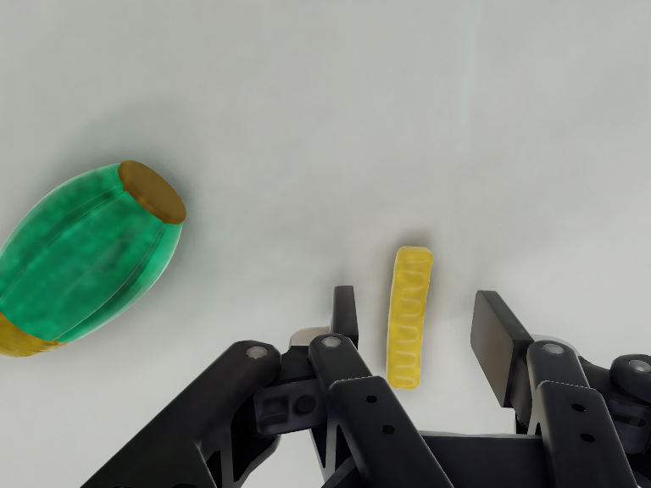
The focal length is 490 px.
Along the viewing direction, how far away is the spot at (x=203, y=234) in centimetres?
17.5 centimetres

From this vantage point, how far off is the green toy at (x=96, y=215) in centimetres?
13.4 centimetres

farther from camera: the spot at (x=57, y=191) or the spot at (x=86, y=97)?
the spot at (x=86, y=97)

